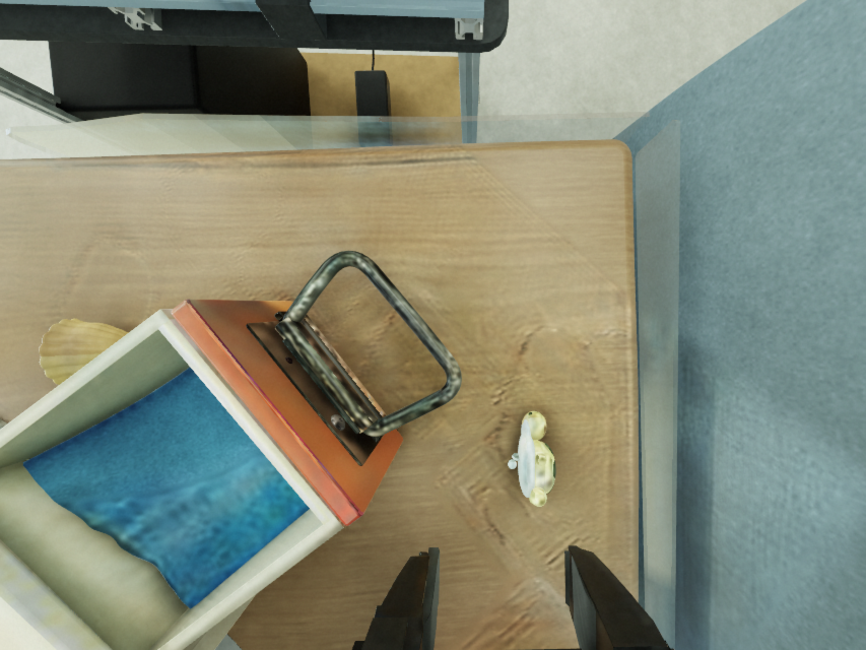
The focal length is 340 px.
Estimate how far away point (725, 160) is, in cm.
23.2
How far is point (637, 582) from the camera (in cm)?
23.6
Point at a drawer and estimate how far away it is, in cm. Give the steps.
Position in the image: (295, 413)
Endpoints: (133, 329), (303, 557)
Apparent size = √((303 − 133)² + (557 − 329)²) = 284 px
Physical size ≈ 11.1 cm
Distance from the camera = focal length × physical size ÷ apparent size = 340 × 11.1 ÷ 284 = 13.3 cm
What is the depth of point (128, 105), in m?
0.382
